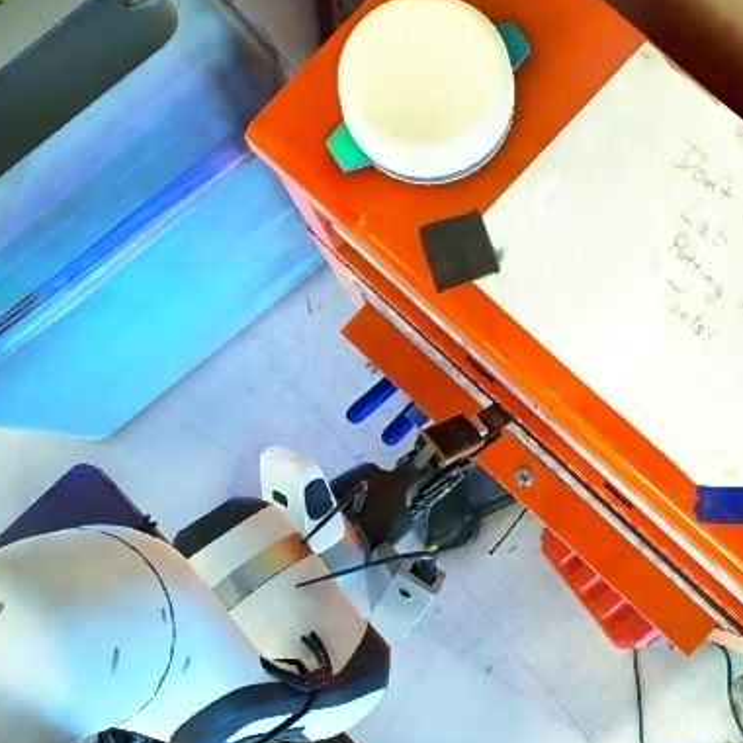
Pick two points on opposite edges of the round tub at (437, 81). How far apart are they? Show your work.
Actual span ≈ 12.3 cm
Opposite edges: (338, 73), (514, 103)
Span in pixels = √((514 - 338)² + (103 - 73)²) = 179 px
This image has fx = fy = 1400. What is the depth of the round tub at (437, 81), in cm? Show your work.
Depth = focal length · actual span / span in pixels = 1400 · 12.3 / 179 = 96.2 cm
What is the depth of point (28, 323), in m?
1.309
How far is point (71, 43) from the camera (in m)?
1.484
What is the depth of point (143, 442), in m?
2.004
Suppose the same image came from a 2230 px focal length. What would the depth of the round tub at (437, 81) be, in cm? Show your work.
Depth = focal length · actual span / span in pixels = 2230 · 12.3 / 179 = 153.2 cm
